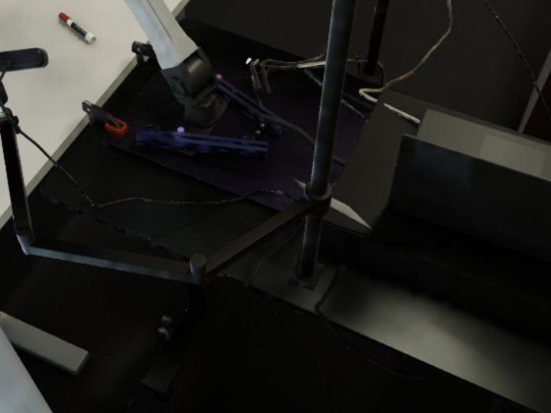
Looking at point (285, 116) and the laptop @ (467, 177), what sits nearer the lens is the laptop @ (467, 177).
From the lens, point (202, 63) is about 1.38 metres away.
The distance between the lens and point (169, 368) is 1.97 metres.
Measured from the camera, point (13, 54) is 1.07 metres away.
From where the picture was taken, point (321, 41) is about 2.91 metres away.
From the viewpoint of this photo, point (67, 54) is 1.61 metres away.
